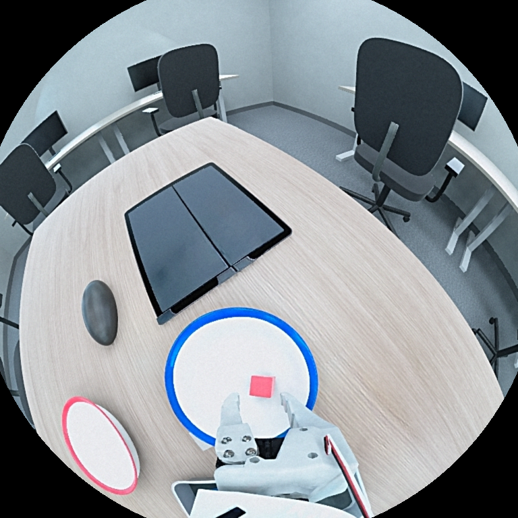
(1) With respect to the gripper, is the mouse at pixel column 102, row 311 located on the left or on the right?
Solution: Left.
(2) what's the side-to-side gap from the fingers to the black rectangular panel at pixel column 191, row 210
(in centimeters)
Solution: Left by 11.2cm.
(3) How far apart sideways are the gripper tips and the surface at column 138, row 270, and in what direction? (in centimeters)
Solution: Left by 18.1cm.
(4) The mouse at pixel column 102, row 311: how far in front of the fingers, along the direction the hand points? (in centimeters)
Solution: Roughly 4.6cm.
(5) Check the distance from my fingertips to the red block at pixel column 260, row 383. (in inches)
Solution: Roughly 0.6in.
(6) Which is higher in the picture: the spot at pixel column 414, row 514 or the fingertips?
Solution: The fingertips.
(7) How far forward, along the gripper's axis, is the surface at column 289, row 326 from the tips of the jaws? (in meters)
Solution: Roughly 0.023m.
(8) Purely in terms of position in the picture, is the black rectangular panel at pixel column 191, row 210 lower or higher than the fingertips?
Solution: Higher.
